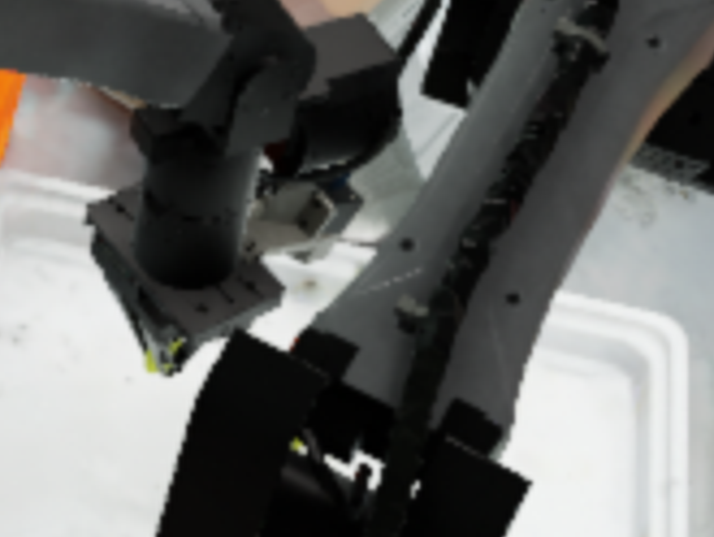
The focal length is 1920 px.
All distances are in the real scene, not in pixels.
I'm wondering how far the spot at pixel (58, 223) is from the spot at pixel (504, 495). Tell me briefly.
About 76.1 cm, straight-line.

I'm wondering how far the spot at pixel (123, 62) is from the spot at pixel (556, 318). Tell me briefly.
About 49.7 cm, straight-line.

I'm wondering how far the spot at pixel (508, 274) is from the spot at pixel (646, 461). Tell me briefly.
About 69.1 cm, straight-line.

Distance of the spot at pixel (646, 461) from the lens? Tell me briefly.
Maybe 119.9 cm.

